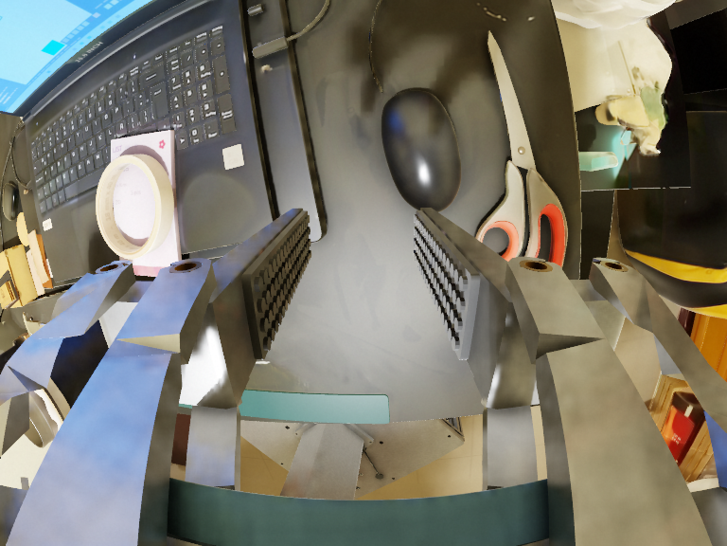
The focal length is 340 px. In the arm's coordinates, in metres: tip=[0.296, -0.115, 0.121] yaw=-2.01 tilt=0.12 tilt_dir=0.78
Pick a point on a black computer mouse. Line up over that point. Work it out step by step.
Black computer mouse: pixel (428, 124)
Spot straight below the gripper: (384, 197)
Gap right in the picture ≈ 0.035 m
Gap up in the picture ≈ 0.060 m
Picture right, in the arm's axes = (cos(yaw), sin(yaw)) = (cos(-2.01), sin(-2.01)) = (-0.425, -0.905)
Picture up, in the arm's axes = (-sin(yaw), cos(yaw)) = (0.905, -0.425)
Move = gap right × picture right + gap up × picture up = 0.035 × (-0.425, -0.905) + 0.060 × (0.905, -0.425) = (0.039, -0.057) m
Target = tip + move = (0.296, -0.115) + (0.039, -0.057) = (0.335, -0.172) m
Distance to move = √(0.039² + (-0.057)²) = 0.069 m
Lined up before the move (within 0.02 m)? 0.069 ≥ 0.02, so no
